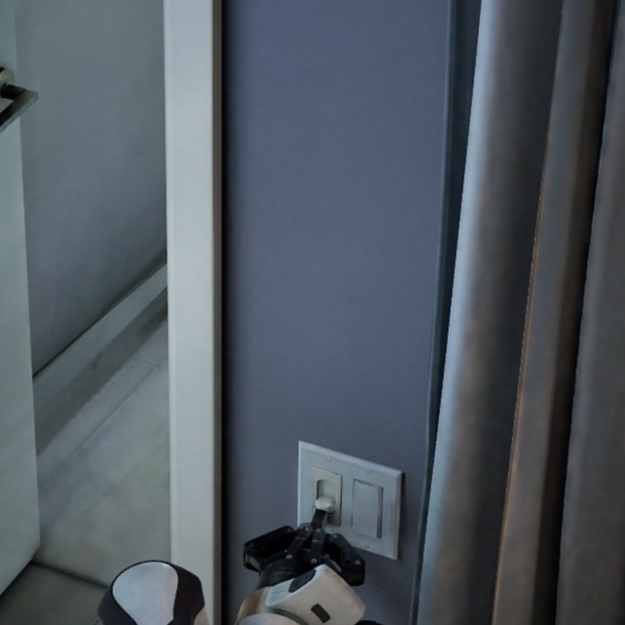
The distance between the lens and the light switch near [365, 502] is 2.59 m.
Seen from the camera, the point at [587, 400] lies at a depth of 2.27 m.
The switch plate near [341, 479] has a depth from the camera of 2.59 m.
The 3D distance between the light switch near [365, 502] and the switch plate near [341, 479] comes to 0.03 m.
